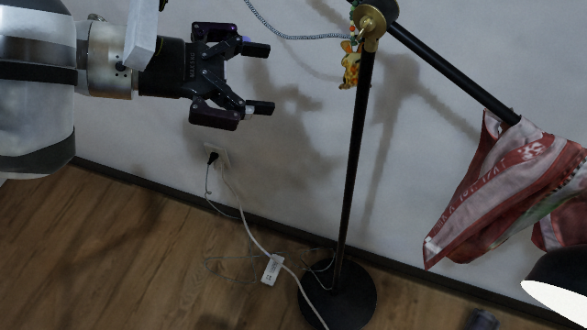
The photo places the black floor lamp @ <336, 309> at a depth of 1.52 m.
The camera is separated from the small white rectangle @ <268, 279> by 1.61 m.
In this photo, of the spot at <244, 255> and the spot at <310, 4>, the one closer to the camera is the spot at <310, 4>.
